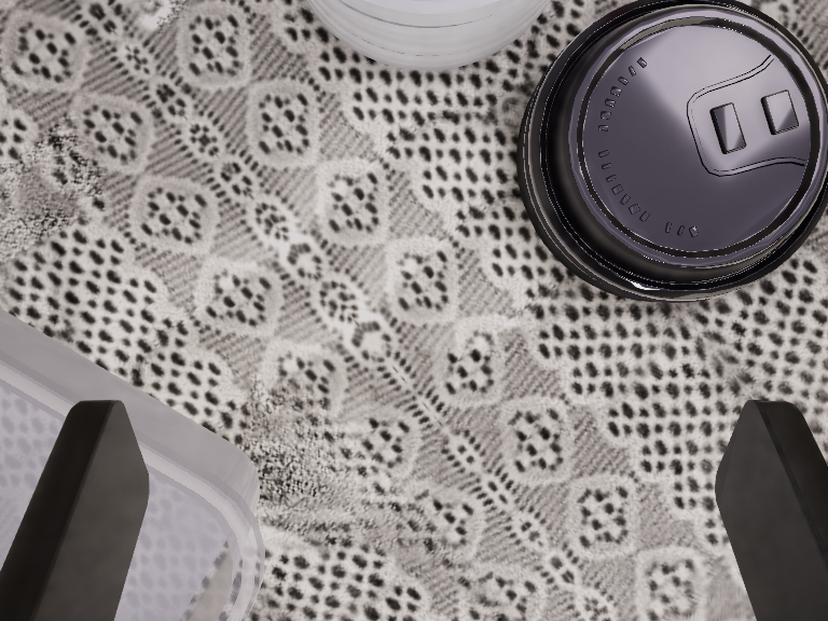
Align with the surface at (691,70): left or right? Answer: right
How close are the fingertips to the surface at (804,61), distance-wise? Roughly is fine. Answer: 0.14 m
how far ahead of the gripper tips is the surface at (691,70) along its axis
Roughly is fine. Answer: 0.10 m
What forward advance puts the fingertips level with the surface at (446,40)? Roughly is fine. Answer: 0.11 m
